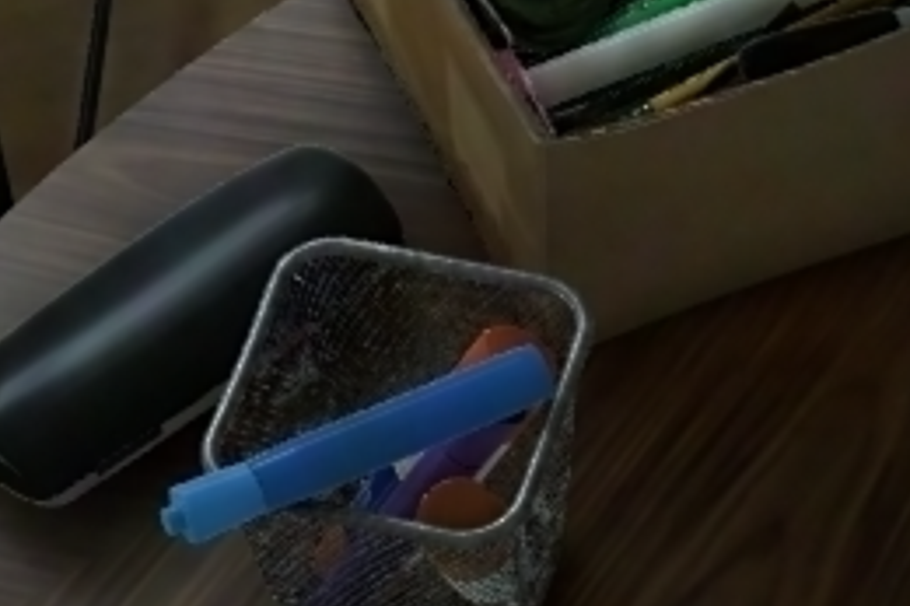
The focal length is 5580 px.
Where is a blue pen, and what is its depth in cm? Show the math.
Position in the image: (337, 467)
Edge pixels: (259, 485), (547, 368)
Span in pixels = √((547 − 259)² + (485 − 368)²) = 311 px
Actual span ≈ 9.2 cm
Distance from the camera = focal length × actual span / span in pixels = 5580 × 9.2 / 311 = 165.1 cm
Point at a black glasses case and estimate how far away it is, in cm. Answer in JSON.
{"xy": [187, 271], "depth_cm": 175.9}
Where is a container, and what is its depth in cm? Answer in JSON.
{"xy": [554, 450], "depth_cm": 164.4}
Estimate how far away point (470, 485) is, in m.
1.62
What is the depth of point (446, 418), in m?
1.60
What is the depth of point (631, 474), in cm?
173.5
